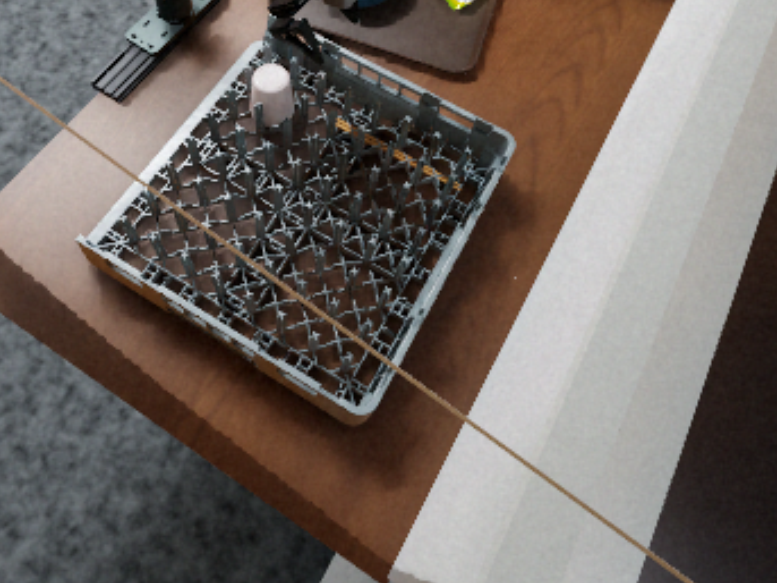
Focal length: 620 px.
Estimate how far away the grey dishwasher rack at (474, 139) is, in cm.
105.4
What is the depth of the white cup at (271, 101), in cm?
101.4
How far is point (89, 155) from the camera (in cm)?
101.3
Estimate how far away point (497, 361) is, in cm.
89.3
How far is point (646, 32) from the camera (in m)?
1.20
